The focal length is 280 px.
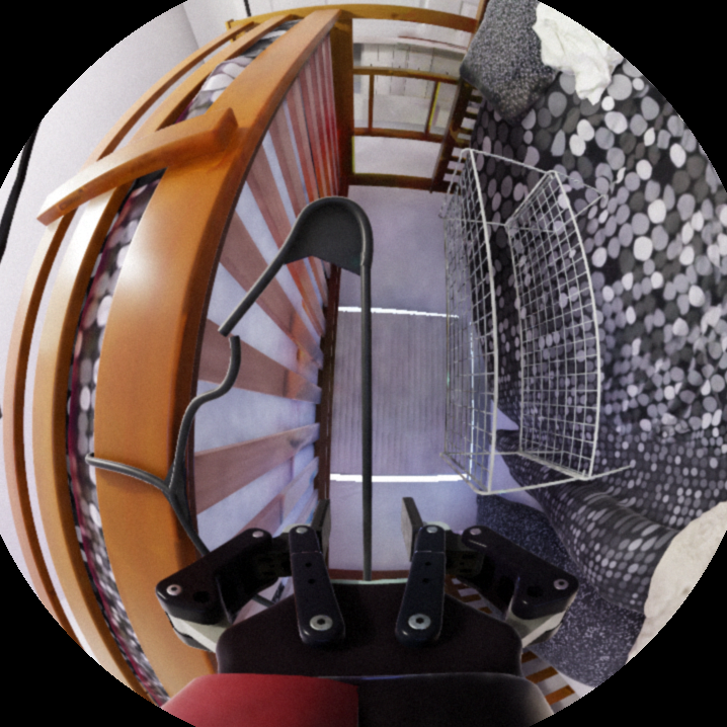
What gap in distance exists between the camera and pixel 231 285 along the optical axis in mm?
328

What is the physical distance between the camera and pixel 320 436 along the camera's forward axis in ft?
3.558

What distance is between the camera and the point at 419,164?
147.6cm

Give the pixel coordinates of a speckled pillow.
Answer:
(514, 95)

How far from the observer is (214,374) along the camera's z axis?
27.2 centimetres

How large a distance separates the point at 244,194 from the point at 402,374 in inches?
39.92

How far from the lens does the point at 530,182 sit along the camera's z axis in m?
0.610

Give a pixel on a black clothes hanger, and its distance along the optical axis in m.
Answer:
(339, 243), 0.139 m

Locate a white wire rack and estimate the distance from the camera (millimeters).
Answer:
(581, 477), 315 millimeters

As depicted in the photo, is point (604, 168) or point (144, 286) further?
point (604, 168)

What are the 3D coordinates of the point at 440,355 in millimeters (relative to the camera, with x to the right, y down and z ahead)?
(357, -35, 1240)

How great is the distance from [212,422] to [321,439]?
824 millimetres

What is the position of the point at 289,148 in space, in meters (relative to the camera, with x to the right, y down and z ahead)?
(-0.146, -0.424, 0.416)

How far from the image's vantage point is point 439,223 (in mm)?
1387

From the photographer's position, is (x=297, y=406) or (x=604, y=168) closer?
(x=604, y=168)

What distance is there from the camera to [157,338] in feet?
0.510

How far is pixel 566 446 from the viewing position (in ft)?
1.742

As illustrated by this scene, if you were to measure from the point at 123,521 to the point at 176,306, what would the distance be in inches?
6.88

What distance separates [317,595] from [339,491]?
1203 millimetres

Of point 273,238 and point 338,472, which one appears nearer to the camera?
point 273,238
